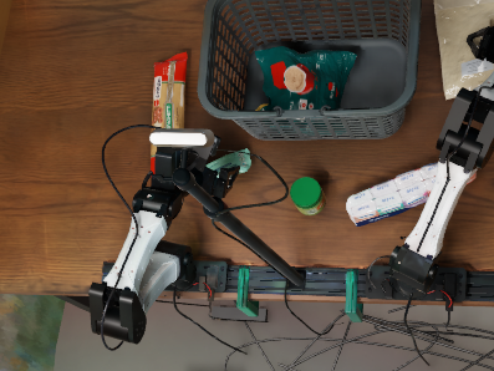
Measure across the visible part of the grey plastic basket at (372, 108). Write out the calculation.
Actual span ≈ 43.6 cm
Edges: (200, 57), (419, 54)
Apparent span = sqrt((419 - 200)^2 + (57 - 54)^2) = 219 px
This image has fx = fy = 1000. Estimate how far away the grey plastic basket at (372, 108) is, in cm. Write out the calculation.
Depth = focal length * actual span / apparent span = 1000 * 43.6 / 219 = 199.1 cm
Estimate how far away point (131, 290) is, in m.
1.88
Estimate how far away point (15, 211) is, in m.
2.46
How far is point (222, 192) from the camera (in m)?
2.11
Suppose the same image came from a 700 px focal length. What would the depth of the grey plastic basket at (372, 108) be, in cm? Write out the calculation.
Depth = focal length * actual span / apparent span = 700 * 43.6 / 219 = 139.4 cm
